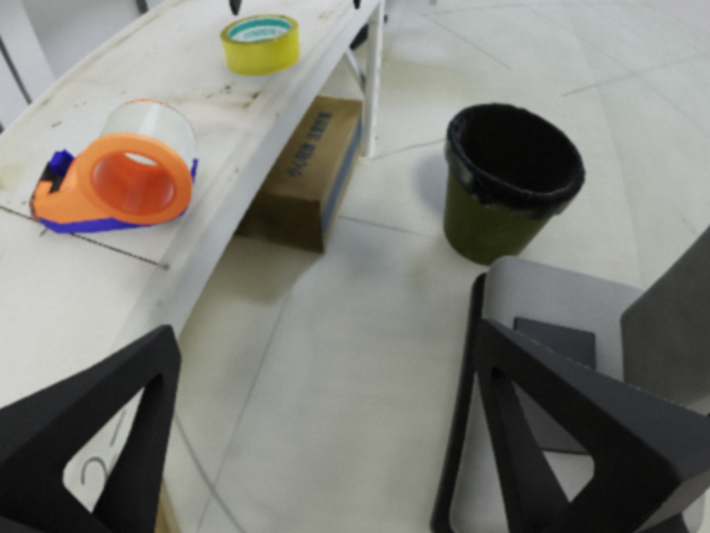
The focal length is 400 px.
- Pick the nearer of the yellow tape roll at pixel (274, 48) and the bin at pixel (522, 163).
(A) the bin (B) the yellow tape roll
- B
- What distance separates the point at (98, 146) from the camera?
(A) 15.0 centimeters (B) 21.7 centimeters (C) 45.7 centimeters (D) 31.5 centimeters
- B
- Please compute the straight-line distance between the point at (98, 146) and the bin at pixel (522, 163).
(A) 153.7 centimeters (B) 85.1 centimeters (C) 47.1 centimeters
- B
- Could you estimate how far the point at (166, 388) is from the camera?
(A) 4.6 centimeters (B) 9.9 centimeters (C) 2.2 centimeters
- B
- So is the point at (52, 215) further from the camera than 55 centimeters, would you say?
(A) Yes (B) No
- B
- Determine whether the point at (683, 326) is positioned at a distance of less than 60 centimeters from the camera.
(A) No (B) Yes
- B
